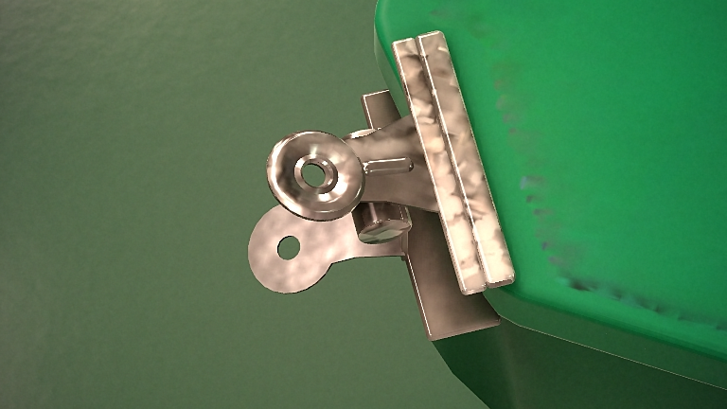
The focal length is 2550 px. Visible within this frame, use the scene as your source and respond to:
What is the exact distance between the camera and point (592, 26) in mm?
703

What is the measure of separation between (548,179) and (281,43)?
104.3 cm

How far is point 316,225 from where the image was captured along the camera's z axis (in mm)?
710

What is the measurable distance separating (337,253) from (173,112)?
1.00m

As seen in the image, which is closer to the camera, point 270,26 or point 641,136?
point 641,136

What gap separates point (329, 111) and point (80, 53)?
0.569 feet

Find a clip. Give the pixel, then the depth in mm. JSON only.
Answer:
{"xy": [368, 200], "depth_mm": 672}

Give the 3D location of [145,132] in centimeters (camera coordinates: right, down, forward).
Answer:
(-14.5, -4.8, 169.1)

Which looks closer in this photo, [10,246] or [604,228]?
[604,228]

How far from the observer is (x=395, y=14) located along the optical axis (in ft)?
2.31

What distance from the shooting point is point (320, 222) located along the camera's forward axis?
0.71 m

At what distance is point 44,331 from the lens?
64.33 inches

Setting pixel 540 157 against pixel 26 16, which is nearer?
pixel 540 157

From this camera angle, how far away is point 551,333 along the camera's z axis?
0.69 m

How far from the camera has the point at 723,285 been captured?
2.202ft

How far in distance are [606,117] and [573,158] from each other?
0.01 meters

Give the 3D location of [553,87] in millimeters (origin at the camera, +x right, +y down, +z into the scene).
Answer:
(52, -32, 696)

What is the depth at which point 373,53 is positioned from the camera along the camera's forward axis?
1.71m
